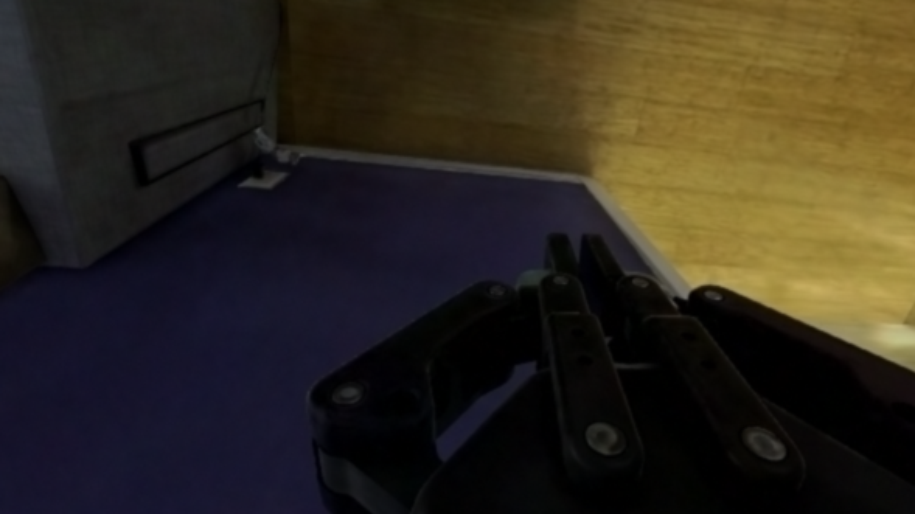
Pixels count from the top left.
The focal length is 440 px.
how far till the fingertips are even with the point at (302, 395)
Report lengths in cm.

22.7

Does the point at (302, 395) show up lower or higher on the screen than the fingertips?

Lower

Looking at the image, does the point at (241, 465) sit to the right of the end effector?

No

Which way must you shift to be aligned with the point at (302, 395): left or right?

left

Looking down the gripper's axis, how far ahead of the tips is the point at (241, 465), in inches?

5.5

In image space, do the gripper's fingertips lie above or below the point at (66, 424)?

Above

